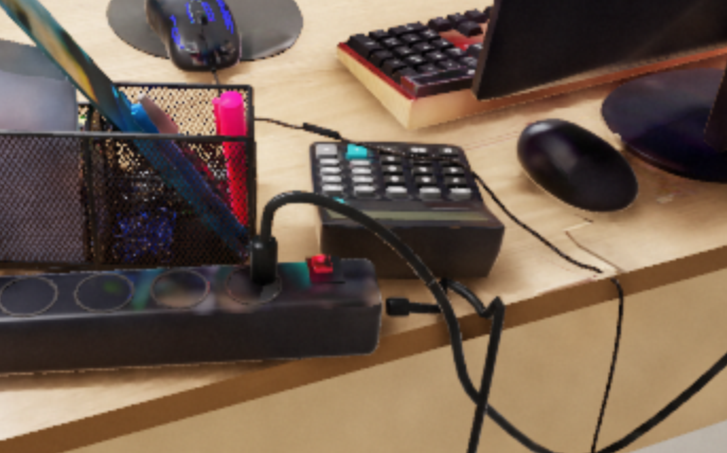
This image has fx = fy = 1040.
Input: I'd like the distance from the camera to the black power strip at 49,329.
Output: 57.3 cm
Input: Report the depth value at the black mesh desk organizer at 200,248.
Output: 69.3 cm
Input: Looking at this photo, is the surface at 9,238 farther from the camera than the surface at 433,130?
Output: no
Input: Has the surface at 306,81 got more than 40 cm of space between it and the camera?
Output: yes
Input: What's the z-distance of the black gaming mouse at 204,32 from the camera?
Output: 87.2 cm
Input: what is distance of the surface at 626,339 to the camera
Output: 93.3 cm
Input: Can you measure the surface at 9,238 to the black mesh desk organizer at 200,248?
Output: 12.3 cm
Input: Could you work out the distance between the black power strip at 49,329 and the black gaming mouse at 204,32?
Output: 37.4 cm
